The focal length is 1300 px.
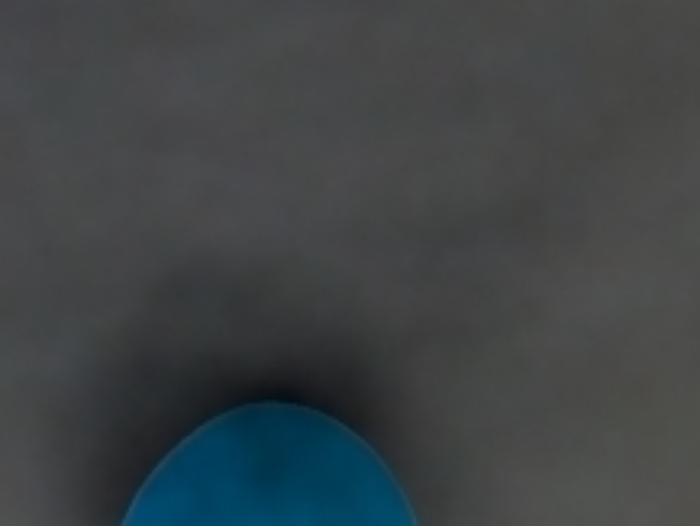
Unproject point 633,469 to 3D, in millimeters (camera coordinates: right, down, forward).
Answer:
(32, 23, 149)

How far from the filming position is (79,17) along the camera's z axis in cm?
13.0

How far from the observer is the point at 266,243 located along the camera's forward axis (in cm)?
14.0

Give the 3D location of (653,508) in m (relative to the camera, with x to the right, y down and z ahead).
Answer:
(0.034, 0.028, 0.150)

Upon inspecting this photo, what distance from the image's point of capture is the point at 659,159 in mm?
139

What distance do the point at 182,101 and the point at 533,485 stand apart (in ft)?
0.192

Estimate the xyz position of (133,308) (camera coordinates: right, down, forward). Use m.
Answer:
(-0.024, 0.005, 0.141)

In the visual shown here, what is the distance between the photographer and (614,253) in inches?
5.61

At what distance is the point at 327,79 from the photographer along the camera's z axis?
0.134m

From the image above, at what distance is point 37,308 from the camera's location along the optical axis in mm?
140

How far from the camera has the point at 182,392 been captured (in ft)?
0.467

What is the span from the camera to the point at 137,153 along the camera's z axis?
13.5 centimetres

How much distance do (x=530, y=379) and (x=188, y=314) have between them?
38 millimetres

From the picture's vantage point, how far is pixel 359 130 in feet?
0.447
